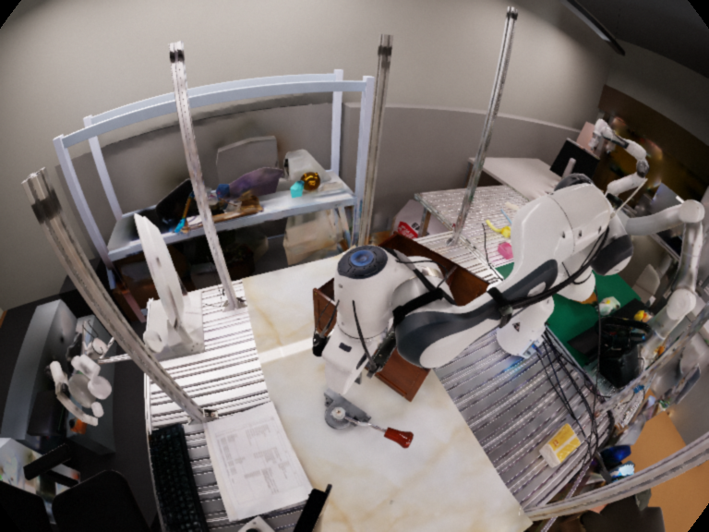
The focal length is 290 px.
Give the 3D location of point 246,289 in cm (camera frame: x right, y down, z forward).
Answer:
(-41.8, 9.1, 108.0)

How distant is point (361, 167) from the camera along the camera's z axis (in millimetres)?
1751

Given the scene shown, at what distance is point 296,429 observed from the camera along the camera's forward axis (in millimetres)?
709

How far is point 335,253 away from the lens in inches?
89.01

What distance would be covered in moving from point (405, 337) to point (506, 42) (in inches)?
42.10

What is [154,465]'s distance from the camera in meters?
0.55

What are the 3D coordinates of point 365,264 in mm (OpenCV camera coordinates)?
(14, -2, 393)

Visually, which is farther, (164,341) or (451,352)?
(164,341)

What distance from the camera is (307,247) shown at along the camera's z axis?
82.62 inches

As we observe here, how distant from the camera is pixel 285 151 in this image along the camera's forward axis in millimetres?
2001

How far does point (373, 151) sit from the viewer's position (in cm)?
90.6

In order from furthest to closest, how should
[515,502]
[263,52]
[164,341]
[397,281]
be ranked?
[263,52], [164,341], [515,502], [397,281]

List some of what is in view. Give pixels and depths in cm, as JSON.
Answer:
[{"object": "yellow tissue pack", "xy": [566, 441], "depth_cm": 60.8}, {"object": "grey mechanism", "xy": [348, 415], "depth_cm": 73.4}, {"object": "black keyboard", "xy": [173, 450], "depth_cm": 58.5}, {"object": "printed paper sheets", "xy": [266, 466], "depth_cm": 61.8}, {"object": "steering wheel", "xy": [612, 364], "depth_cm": 81.0}]

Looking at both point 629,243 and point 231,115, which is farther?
point 231,115

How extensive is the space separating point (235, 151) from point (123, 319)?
1.58m

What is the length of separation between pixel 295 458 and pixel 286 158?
168.4 cm

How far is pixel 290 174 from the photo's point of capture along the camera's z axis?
1841mm

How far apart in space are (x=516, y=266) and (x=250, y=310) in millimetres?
892
